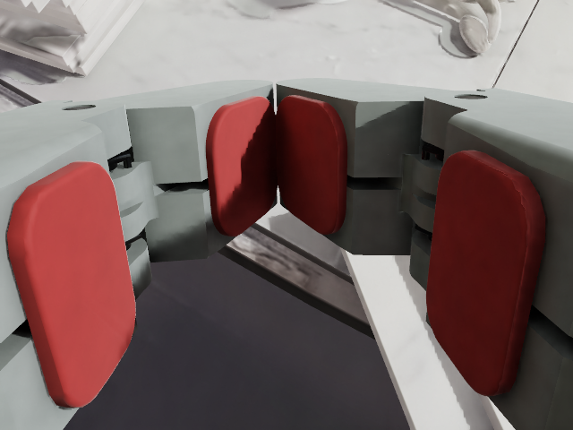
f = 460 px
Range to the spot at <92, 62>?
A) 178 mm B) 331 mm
B) 331 mm

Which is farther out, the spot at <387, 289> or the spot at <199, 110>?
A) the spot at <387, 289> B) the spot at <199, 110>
A) the spot at <387, 289>

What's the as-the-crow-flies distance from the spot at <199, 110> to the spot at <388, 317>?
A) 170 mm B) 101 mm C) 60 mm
A) 170 mm

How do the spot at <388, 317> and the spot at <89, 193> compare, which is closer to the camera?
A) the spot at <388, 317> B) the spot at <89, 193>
B) the spot at <89, 193>

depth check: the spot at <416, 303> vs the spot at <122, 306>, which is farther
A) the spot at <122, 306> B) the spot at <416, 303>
B) the spot at <416, 303>

